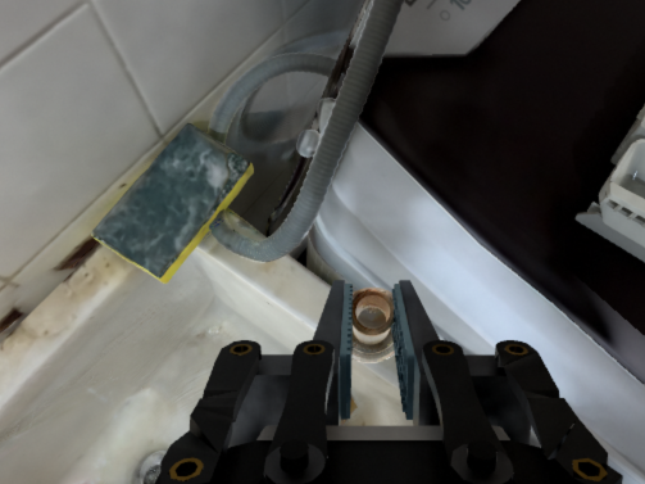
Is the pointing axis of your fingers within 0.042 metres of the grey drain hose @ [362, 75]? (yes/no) no
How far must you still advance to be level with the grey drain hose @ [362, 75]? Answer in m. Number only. 0.110
